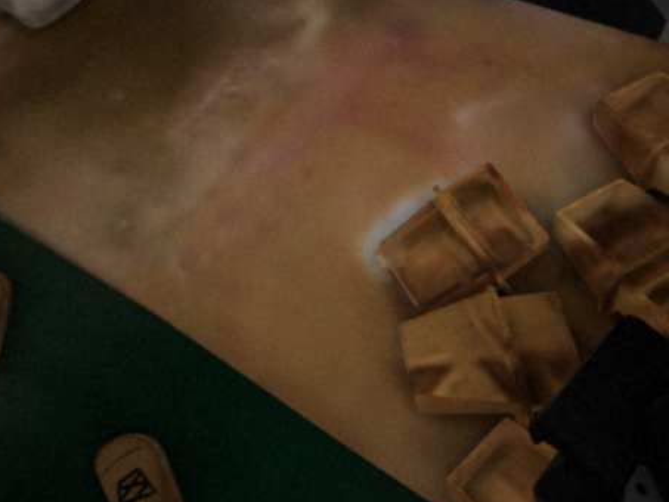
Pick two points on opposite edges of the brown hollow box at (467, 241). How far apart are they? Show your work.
Physical size ~ 8.7 cm
Edges: (398, 296), (520, 200)
Apparent size = sqrt((520 - 398)**2 + (296 - 200)**2) = 155 px
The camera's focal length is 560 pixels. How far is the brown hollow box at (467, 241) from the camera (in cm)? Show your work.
Distance from the camera = focal length * physical size / apparent size = 560 * 8.7 / 155 = 31.4 cm
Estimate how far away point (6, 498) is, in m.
0.34
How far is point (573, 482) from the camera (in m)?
0.17
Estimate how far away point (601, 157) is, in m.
0.35
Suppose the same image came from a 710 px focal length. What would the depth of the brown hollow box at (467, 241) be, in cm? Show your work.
Distance from the camera = focal length * physical size / apparent size = 710 * 8.7 / 155 = 39.9 cm
